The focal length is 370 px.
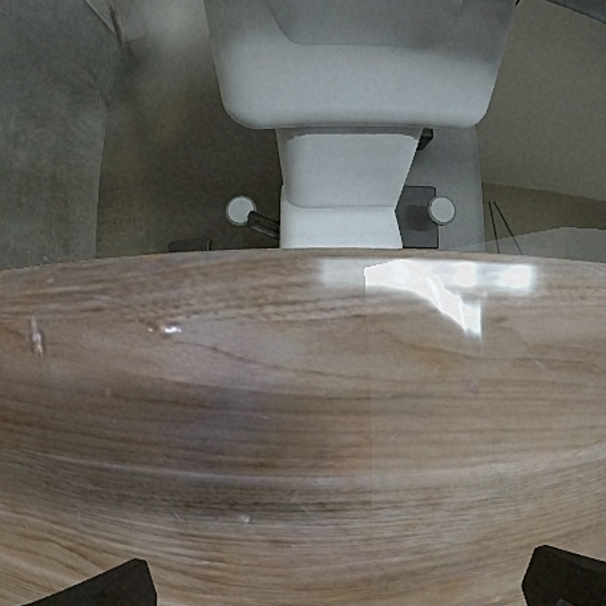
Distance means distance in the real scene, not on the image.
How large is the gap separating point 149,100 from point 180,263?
1153mm

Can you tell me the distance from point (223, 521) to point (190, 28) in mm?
1388

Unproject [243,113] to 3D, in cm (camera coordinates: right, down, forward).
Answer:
(-6.5, -20.8, 37.2)

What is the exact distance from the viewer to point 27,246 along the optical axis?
724 mm

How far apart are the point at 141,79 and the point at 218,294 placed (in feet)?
4.06

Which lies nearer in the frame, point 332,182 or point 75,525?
point 75,525

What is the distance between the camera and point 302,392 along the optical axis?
168 mm

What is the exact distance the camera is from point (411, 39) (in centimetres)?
28.9

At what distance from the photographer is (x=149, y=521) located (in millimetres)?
175

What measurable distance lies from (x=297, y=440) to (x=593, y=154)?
4.776ft

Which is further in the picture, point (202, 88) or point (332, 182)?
point (202, 88)

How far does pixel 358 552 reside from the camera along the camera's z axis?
0.17 m

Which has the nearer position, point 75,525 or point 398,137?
point 75,525

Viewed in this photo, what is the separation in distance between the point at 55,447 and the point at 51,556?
10.1 cm

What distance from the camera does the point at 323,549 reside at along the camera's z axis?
173 millimetres

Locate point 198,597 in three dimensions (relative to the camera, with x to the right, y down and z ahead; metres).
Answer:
(-0.067, 0.184, 0.177)

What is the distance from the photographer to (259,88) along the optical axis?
343 millimetres

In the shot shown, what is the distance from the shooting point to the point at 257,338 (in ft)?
0.55

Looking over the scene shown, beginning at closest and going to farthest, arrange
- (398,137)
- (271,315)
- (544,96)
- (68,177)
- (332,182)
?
(271,315)
(398,137)
(332,182)
(68,177)
(544,96)

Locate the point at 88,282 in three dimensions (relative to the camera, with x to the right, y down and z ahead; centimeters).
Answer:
(-10.9, -1.2, 16.9)

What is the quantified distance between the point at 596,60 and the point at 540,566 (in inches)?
70.58

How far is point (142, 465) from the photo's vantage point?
0.567 feet

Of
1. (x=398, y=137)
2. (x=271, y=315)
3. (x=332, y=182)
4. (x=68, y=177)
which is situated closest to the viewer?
(x=271, y=315)
